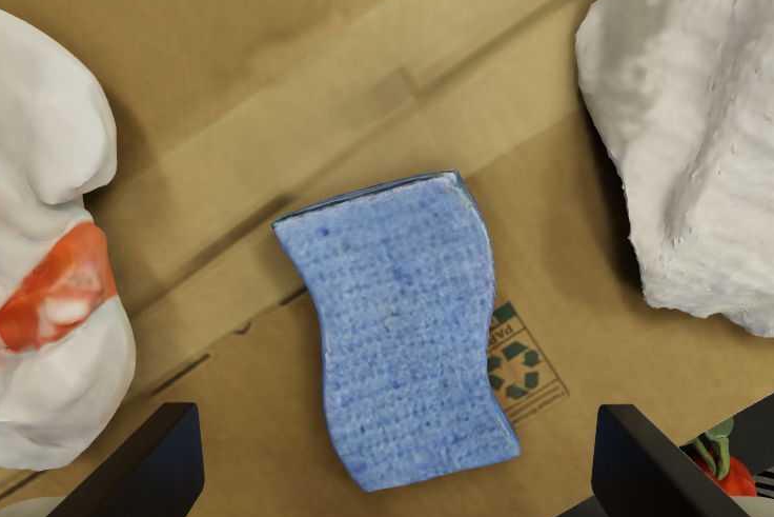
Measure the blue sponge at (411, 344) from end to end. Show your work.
True span ≈ 11.1 cm
Edges: (368, 187), (447, 473)
Span in pixels = √((447 − 368)² + (473 − 187)²) = 297 px
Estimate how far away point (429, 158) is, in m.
0.17
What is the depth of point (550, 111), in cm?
16.0
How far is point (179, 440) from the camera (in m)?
0.09
